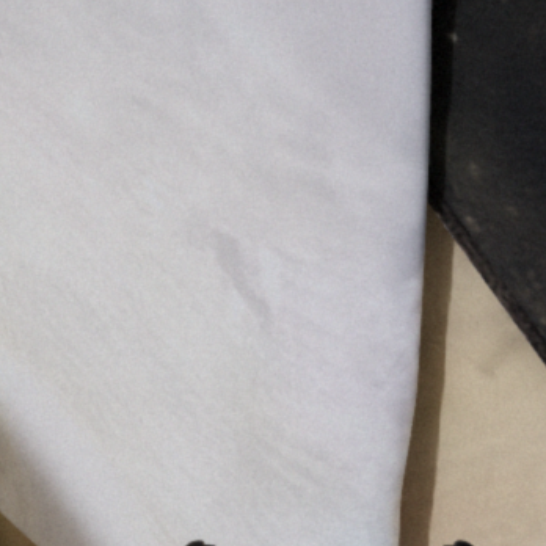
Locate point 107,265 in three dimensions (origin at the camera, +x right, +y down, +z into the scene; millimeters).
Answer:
(-32, -1, 239)

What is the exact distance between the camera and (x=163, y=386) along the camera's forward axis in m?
0.248

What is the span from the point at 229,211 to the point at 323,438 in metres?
0.046

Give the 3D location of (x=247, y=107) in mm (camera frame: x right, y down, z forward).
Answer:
(-4, -24, 178)

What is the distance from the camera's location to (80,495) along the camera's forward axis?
315mm

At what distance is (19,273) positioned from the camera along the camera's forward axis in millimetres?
283

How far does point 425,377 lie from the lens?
8.49 inches

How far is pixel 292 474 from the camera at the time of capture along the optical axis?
0.737ft

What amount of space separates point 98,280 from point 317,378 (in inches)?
2.42

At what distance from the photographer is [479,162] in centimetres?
17.1

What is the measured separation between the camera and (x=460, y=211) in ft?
0.589

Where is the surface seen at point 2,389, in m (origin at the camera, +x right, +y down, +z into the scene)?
(-0.073, 0.032, 0.326)

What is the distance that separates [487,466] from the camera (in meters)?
0.219

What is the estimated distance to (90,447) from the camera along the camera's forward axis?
11.80 inches
